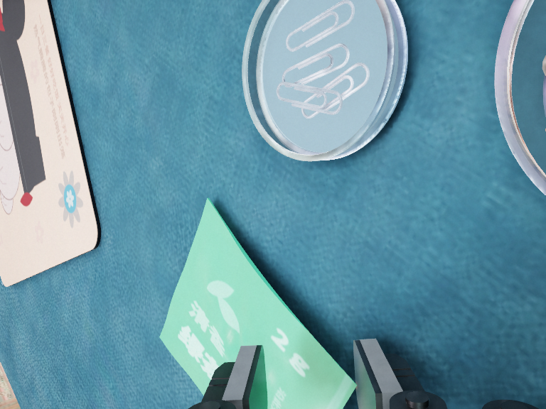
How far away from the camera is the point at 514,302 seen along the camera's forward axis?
0.120 meters

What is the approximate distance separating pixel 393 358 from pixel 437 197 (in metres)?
0.049

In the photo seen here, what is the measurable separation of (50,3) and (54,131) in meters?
0.076

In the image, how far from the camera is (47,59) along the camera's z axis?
0.293 m

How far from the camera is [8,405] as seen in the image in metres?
0.709

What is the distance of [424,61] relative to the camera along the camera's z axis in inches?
5.10

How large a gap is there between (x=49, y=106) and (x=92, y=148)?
0.056 m

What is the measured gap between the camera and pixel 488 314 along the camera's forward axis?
0.412 ft

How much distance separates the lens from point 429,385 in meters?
0.140

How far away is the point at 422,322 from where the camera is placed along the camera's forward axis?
0.456 feet

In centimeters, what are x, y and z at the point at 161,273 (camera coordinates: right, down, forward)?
(-5.6, 3.4, 23.5)

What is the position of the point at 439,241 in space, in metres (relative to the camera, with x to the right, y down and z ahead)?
(0.047, 0.011, 0.133)

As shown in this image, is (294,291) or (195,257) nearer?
(294,291)

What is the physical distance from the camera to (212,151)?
197 mm

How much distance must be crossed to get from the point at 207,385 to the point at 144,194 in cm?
9.8

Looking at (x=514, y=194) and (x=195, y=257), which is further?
(x=195, y=257)

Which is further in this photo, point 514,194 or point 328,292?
point 328,292
